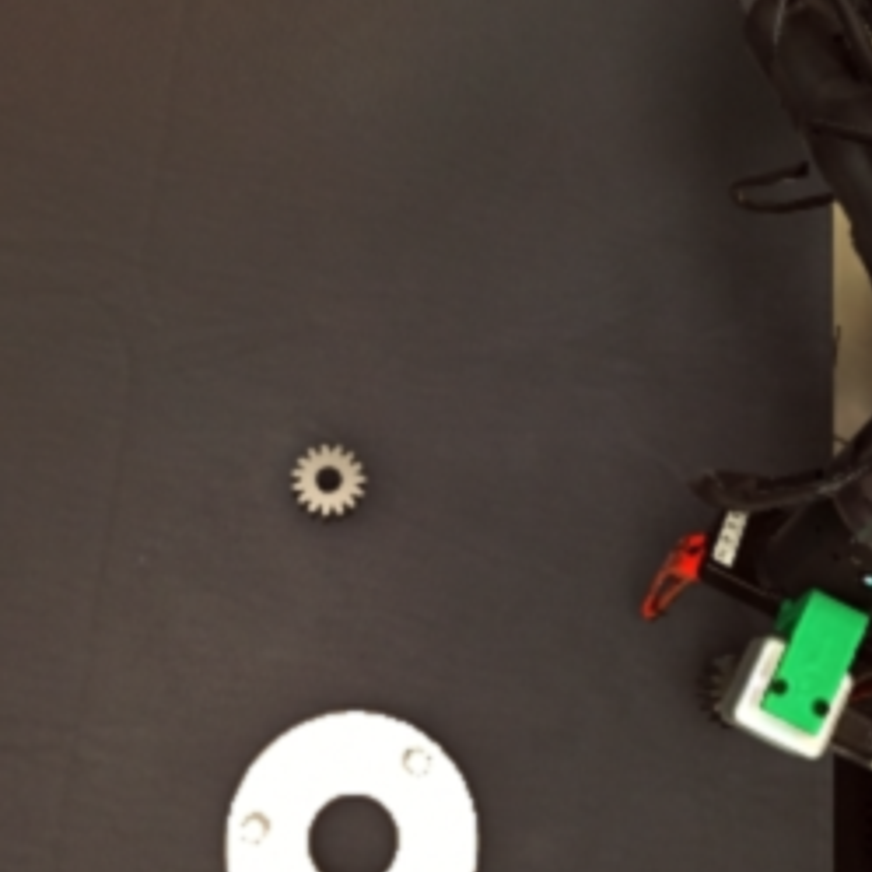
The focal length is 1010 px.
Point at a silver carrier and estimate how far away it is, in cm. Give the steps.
Location: (439, 842)
Edges: (228, 843), (475, 843)
Size in the image = 475 − 228 = 247 px
Real size ≈ 13.5 cm
Distance = focal length × real size / size in the image = 1010 × 13.5 / 247 = 55.2 cm
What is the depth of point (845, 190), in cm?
39.2
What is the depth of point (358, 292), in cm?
63.5
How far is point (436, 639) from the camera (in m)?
0.593
